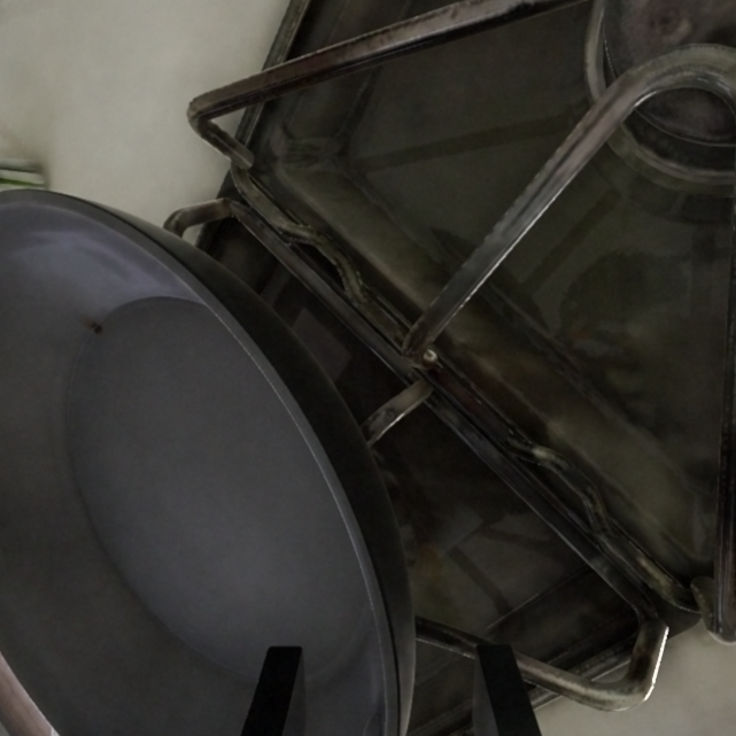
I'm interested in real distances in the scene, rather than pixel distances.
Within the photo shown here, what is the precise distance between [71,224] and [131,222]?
4.6 cm

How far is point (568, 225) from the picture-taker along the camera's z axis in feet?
0.501

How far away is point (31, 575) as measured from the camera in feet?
0.698

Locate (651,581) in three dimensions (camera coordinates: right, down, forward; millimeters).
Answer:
(84, 63, 136)

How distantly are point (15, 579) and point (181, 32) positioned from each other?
23.2 cm

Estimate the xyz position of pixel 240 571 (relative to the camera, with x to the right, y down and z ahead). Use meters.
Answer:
(-0.046, 0.074, 0.176)

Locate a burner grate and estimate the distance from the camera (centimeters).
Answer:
[648, 635], 13.4 centimeters

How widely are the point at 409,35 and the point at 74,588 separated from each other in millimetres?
244

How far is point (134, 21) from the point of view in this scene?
0.201 meters

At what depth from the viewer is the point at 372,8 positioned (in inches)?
6.26

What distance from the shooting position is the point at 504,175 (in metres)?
0.159

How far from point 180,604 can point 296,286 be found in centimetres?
14.2

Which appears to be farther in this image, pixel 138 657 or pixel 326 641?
pixel 138 657

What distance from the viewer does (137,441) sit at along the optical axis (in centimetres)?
18.9

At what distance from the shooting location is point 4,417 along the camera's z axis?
20.3cm

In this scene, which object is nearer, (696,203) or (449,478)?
(696,203)

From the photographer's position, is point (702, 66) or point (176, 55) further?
point (176, 55)

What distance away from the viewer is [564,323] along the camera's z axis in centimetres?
15.9
